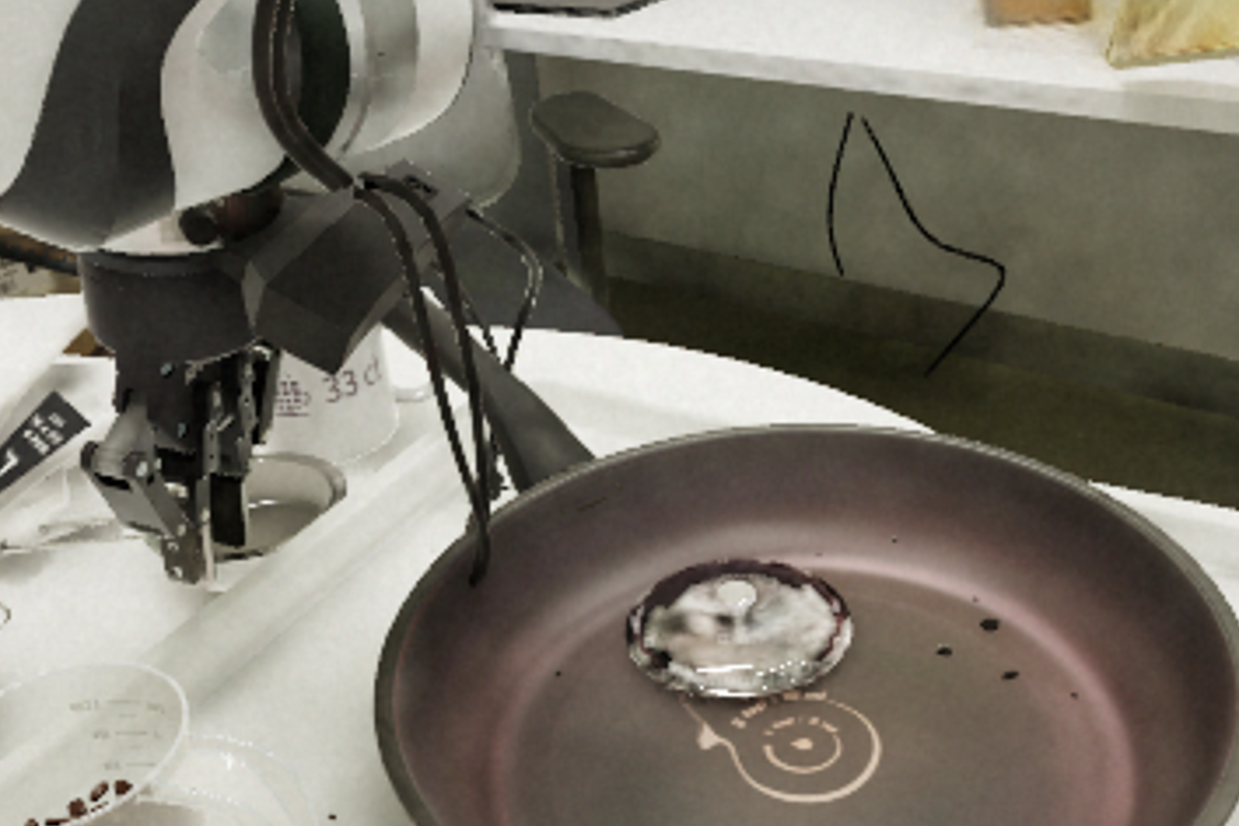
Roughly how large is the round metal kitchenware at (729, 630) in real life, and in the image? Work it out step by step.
True size ≈ 9.5 cm
Edges: (626, 630), (849, 630)
Size in pixels = 849 - 626 = 223 px
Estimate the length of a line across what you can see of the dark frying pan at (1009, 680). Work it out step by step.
True size ≈ 30.3 cm
Edges: (386, 633), (1231, 813)
Size in pixels = sqrt((1231 - 386)^2 + (813 - 633)^2) = 864 px
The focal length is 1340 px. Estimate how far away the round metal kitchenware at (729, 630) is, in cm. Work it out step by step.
Distance = focal length * true size / size in pixels = 1340 * 9.5 / 223 = 57.1 cm
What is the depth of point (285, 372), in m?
0.712
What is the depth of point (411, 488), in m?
0.675
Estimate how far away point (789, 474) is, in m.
0.626
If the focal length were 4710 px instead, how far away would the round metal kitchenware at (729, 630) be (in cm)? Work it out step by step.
Distance = focal length * true size / size in pixels = 4710 * 9.5 / 223 = 200.7 cm
